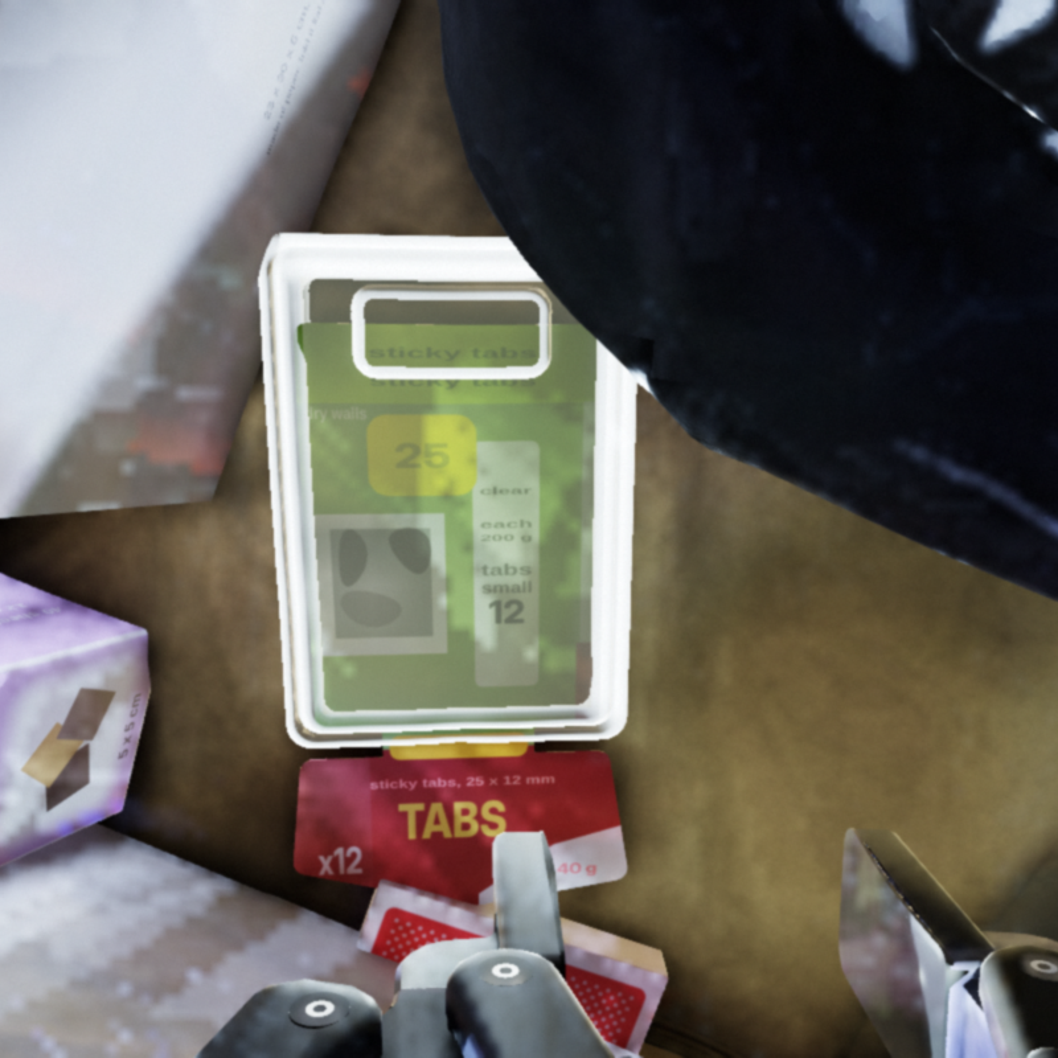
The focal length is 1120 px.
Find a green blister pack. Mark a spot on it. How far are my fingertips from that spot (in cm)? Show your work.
Where the fingertips would meet: at (688, 888), depth ≈ 16.3 cm
Green blister pack: at (427, 480), depth ≈ 30.0 cm
Forward = object depth − fingertip depth = 30.0 − 16.3 = 13.7 cm
Right of the fingertips ≈ -5.0 cm
Down from the fingertips ≈ -6.6 cm
Distance = √(forward² + right² + down²) = √(13.7² + (-5.0)² + (-6.6)²) = 16.0 cm
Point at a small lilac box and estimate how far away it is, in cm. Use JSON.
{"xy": [13, 721], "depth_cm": 28.6}
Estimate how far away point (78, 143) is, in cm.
21.1
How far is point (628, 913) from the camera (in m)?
0.36
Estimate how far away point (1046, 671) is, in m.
0.29
